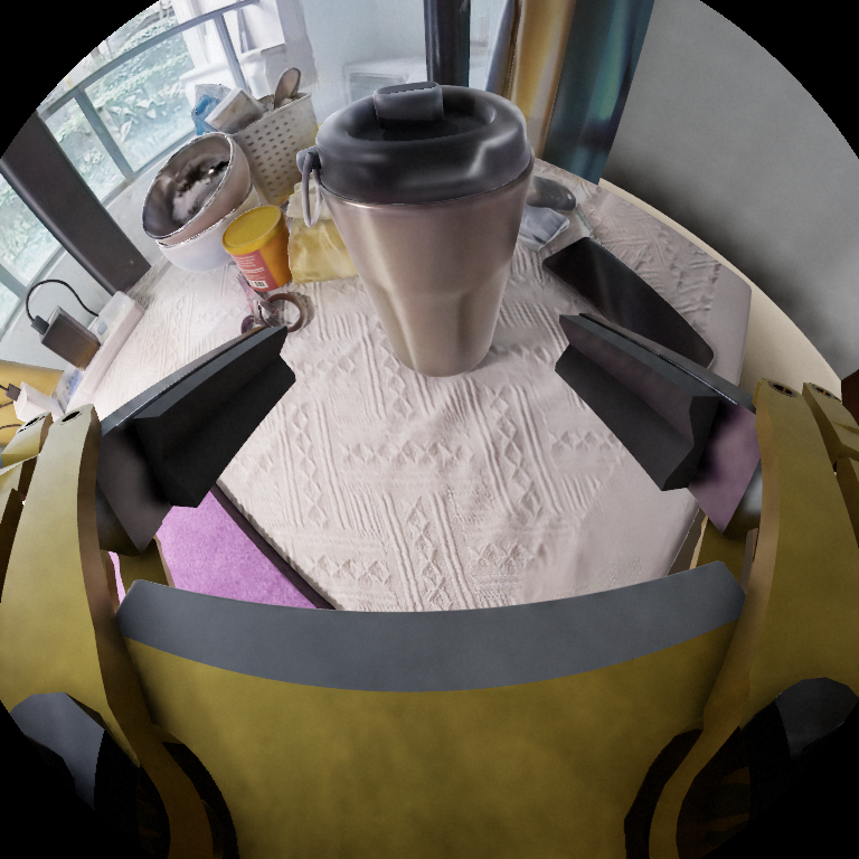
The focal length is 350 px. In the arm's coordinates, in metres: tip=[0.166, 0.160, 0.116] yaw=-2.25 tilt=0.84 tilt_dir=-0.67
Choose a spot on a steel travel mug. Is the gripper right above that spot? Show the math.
Steel travel mug: at (398, 261)
Where the gripper would land: (430, 429)
Offset right in the picture ~ -0.009 m
Offset up in the picture ~ 0.029 m
Picture right, in the arm's axes = (cos(yaw), sin(yaw)) = (cos(-2.25), sin(-2.25)) = (-0.628, -0.778)
Picture up, in the arm's axes = (-sin(yaw), cos(yaw)) = (0.778, -0.628)
Move = offset right * picture right + offset up * picture up = -0.009 * (-0.628, -0.778) + 0.029 * (0.778, -0.628) = (0.028, -0.011) m
Target = tip + move = (0.166, 0.160) + (0.028, -0.011) = (0.194, 0.149) m
Length of the move = sqrt(0.028**2 + (-0.011)**2) = 0.030 m
Lined up (within 0.02 m)? 0.030 >= 0.02, so no
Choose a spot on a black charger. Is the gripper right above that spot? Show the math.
Black charger: at (65, 328)
Where the gripper would land: (430, 429)
Offset right in the picture ~ -0.361 m
Offset up in the picture ~ 0.100 m
Picture right, in the arm's axes = (cos(yaw), sin(yaw)) = (cos(-2.25), sin(-2.25)) = (-0.628, -0.778)
Picture up, in the arm's axes = (-sin(yaw), cos(yaw)) = (0.778, -0.628)
Move = offset right * picture right + offset up * picture up = -0.361 * (-0.628, -0.778) + 0.100 * (0.778, -0.628) = (0.305, 0.218) m
Target = tip + move = (0.166, 0.160) + (0.305, 0.218) = (0.471, 0.378) m
Length of the move = sqrt(0.305**2 + 0.218**2) = 0.375 m
Lined up (within 0.02 m)? 0.375 >= 0.02, so no
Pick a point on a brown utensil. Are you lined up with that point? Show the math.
Brown utensil: at (289, 84)
Where the gripper would land: (430, 429)
Offset right in the picture ~ -0.135 m
Offset up in the picture ~ 0.349 m
Picture right, in the arm's axes = (cos(yaw), sin(yaw)) = (cos(-2.25), sin(-2.25)) = (-0.628, -0.778)
Picture up, in the arm's axes = (-sin(yaw), cos(yaw)) = (0.778, -0.628)
Move = offset right * picture right + offset up * picture up = -0.135 * (-0.628, -0.778) + 0.349 * (0.778, -0.628) = (0.356, -0.114) m
Target = tip + move = (0.166, 0.160) + (0.356, -0.114) = (0.522, 0.046) m
Length of the move = sqrt(0.356**2 + (-0.114)**2) = 0.374 m
Lined up (within 0.02 m)? 0.374 >= 0.02, so no
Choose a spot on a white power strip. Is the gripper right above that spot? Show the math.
White power strip: at (109, 326)
Where the gripper would land: (430, 429)
Offset right in the picture ~ -0.357 m
Offset up in the picture ~ 0.133 m
Picture right, in the arm's axes = (cos(yaw), sin(yaw)) = (cos(-2.25), sin(-2.25)) = (-0.628, -0.778)
Picture up, in the arm's axes = (-sin(yaw), cos(yaw)) = (0.778, -0.628)
Move = offset right * picture right + offset up * picture up = -0.357 * (-0.628, -0.778) + 0.133 * (0.778, -0.628) = (0.328, 0.194) m
Target = tip + move = (0.166, 0.160) + (0.328, 0.194) = (0.494, 0.354) m
Length of the move = sqrt(0.328**2 + 0.194**2) = 0.381 m
Lined up (within 0.02 m)? 0.381 >= 0.02, so no
